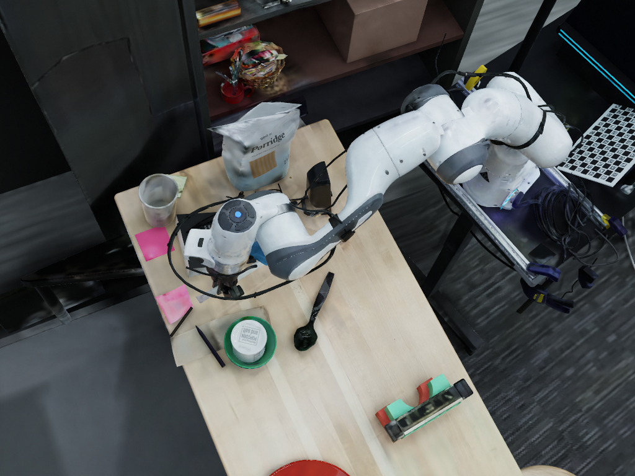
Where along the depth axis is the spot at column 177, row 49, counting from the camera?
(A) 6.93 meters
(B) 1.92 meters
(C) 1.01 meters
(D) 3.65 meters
(B)
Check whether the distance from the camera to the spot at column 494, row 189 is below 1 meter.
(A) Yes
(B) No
(B)
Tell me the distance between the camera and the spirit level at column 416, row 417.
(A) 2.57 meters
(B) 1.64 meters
(B)
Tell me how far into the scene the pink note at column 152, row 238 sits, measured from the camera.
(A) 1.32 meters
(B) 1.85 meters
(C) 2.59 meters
(B)
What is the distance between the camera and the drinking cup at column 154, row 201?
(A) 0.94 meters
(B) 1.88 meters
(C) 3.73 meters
(B)
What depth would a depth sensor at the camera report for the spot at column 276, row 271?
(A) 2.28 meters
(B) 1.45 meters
(B)
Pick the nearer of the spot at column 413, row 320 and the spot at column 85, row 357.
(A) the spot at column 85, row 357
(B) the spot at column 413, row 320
(B)
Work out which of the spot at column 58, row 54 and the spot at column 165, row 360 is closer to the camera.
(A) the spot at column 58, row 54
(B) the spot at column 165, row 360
(A)
